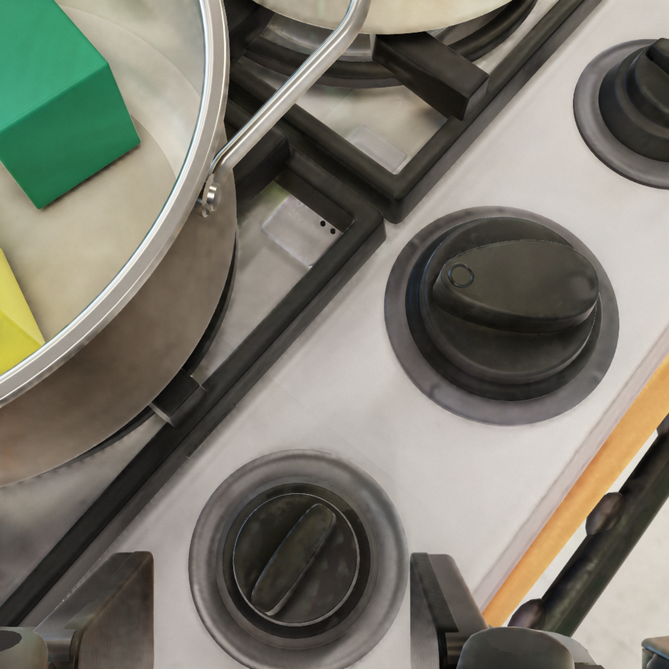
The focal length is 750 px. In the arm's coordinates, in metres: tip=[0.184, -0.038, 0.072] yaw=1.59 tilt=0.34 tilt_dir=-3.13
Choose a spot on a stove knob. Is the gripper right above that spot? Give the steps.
Stove knob: at (301, 578)
Where the gripper would land: (289, 615)
Error right in the picture ≈ 0.003 m
Error up in the picture ≈ 0.007 m
Picture right, in the arm's axes = (cos(yaw), sin(yaw)) = (cos(1.59), sin(1.59)) = (-0.019, 1.000)
Picture up, in the arm's axes = (-sin(yaw), cos(yaw)) = (-1.000, -0.019)
Move = error right × picture right + error up × picture up = 0.003 × (-0.019, 1.000) + 0.007 × (-1.000, -0.019) = (-0.007, 0.003) m
New position = tip + move = (0.184, -0.038) + (-0.007, 0.003) = (0.177, -0.035) m
Distance to move = √((-0.007)² + 0.003²) = 0.008 m
Lined up (within 0.02 m)? 0.008 < 0.02, so yes
